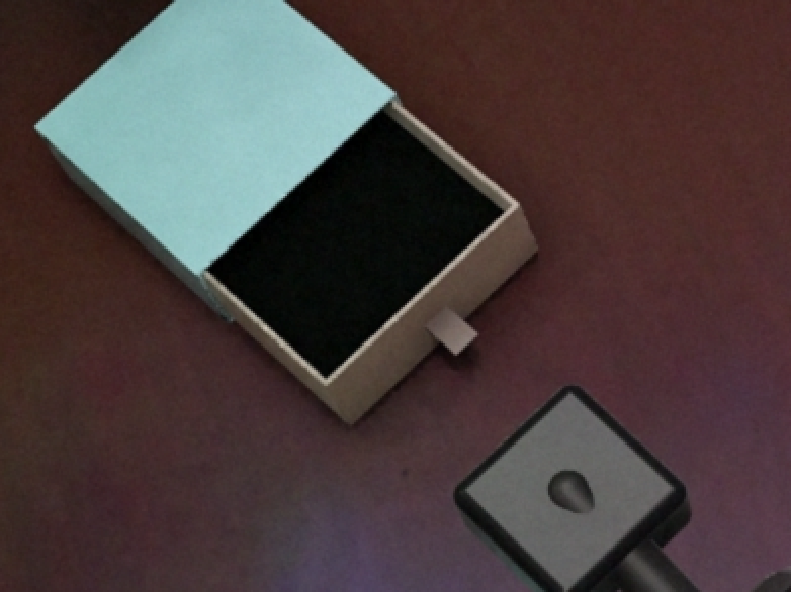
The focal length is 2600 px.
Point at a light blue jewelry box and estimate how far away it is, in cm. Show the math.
Position in the image: (207, 85)
Endpoints: (198, 295), (386, 86)
Size in the image = √((386 - 198)² + (295 - 86)²) = 281 px
True size ≈ 9.5 cm
Depth = focal length · true size / size in the image = 2600 · 9.5 / 281 = 87.9 cm
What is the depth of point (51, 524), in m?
0.88
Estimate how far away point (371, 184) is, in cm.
88.4
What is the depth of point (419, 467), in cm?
85.8
